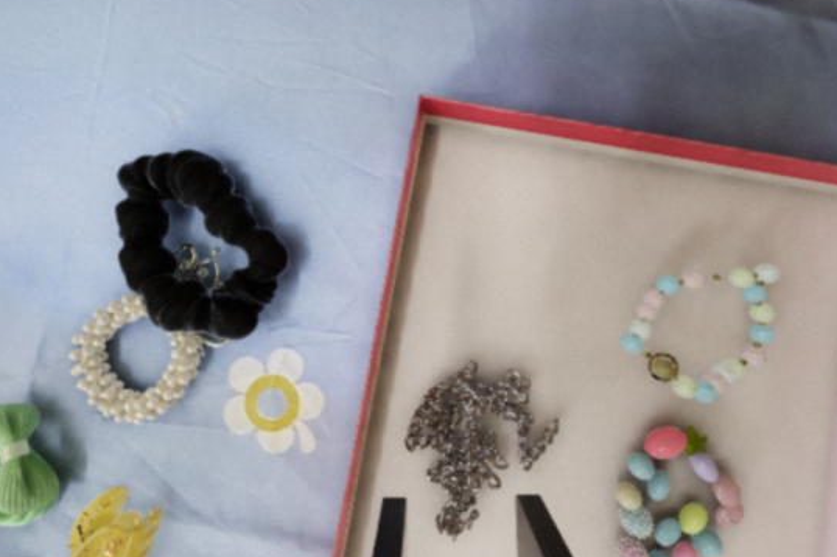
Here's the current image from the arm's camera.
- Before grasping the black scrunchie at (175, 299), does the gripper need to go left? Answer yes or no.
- yes
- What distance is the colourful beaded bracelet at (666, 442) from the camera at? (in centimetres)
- 15.6 centimetres
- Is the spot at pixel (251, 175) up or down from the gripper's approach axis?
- up
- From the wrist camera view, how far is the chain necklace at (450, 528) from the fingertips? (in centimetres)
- 6.1 centimetres
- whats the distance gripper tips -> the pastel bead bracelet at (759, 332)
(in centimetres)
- 15.3 centimetres
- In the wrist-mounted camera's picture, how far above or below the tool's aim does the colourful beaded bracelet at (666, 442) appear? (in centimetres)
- up: 0.3 centimetres
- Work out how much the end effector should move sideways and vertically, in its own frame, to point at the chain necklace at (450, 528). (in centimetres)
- right: 0.1 centimetres / down: 3.0 centimetres
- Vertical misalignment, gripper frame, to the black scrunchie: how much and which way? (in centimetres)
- up: 6.3 centimetres
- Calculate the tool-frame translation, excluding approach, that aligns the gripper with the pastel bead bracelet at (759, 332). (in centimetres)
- right: 13.5 centimetres / up: 4.8 centimetres
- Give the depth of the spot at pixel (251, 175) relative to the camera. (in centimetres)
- 18.0 centimetres
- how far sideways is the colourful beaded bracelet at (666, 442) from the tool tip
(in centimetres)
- right: 9.2 centimetres
